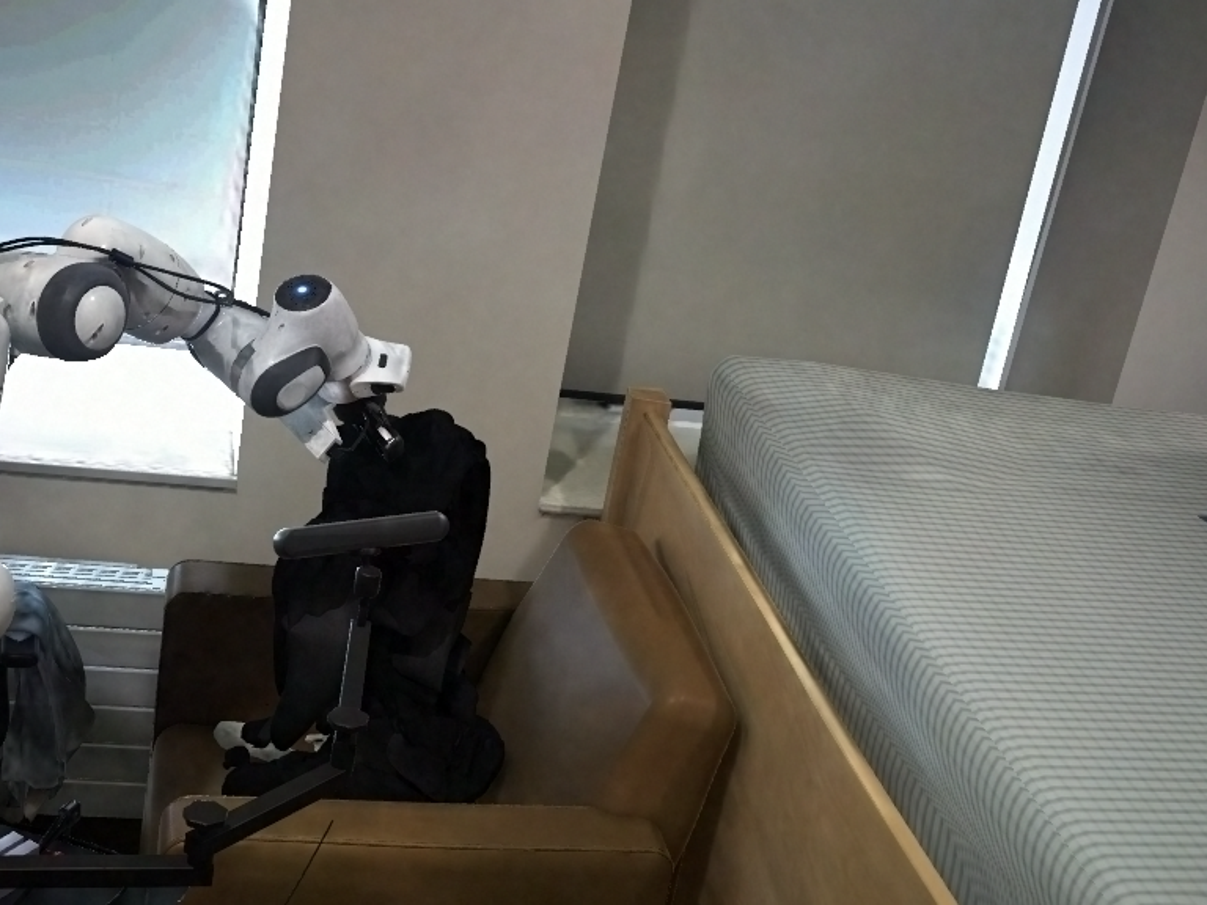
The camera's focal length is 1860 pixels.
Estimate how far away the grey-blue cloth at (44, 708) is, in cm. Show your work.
Actual size: about 32.6 cm
Opposite edges: (37, 812), (53, 605)
Apparent size = sqrt((53 - 37)^2 + (812 - 605)^2) = 208 px
Depth = focal length * actual size / apparent size = 1860 * 32.6 / 208 = 291.5 cm
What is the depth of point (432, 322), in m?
3.12
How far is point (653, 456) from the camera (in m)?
3.10
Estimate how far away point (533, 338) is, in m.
3.17
